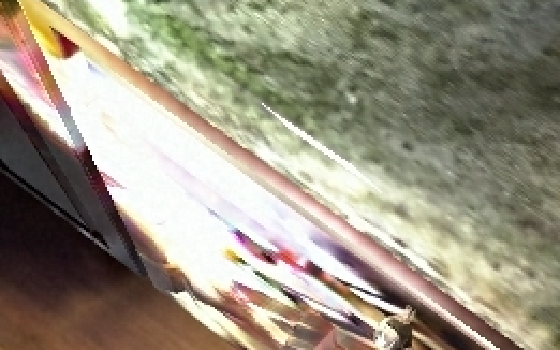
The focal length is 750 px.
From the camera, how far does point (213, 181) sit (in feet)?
1.321

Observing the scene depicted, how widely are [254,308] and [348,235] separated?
0.329 m

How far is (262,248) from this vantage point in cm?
45.8

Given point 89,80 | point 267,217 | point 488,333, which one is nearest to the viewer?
point 488,333

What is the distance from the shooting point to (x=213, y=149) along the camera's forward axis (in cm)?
36.2

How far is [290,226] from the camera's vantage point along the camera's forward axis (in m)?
0.379

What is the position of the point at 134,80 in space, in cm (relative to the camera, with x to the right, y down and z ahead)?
(-6.7, -4.3, 34.7)

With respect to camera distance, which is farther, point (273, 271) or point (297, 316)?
point (297, 316)

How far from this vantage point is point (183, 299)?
0.944 meters

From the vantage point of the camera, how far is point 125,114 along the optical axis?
0.408m

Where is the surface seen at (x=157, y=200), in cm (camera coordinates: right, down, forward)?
(-9.4, 2.0, 57.0)

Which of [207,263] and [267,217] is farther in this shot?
[207,263]

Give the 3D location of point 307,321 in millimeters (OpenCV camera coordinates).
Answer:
(21, 111, 558)

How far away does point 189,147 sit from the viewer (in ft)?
1.246

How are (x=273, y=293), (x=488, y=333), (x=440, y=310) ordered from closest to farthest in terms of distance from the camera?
(x=488, y=333), (x=440, y=310), (x=273, y=293)

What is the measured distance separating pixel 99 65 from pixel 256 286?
0.242 m

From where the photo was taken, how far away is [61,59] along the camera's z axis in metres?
0.395

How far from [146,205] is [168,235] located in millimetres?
93

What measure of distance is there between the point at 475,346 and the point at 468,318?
0.036 m

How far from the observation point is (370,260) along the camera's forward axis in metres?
0.348

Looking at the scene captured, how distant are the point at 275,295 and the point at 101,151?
0.160 meters

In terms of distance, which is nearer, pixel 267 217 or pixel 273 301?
pixel 267 217

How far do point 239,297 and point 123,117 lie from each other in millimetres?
274
